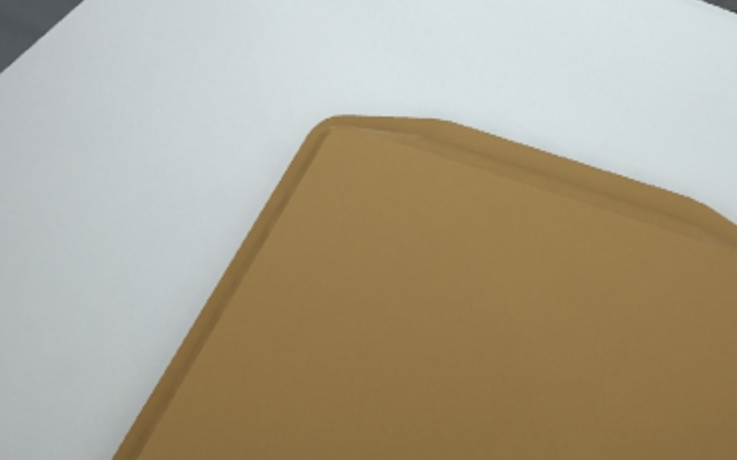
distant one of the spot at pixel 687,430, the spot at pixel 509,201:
the spot at pixel 509,201
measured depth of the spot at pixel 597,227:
602 mm
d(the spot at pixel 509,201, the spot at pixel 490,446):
154 mm
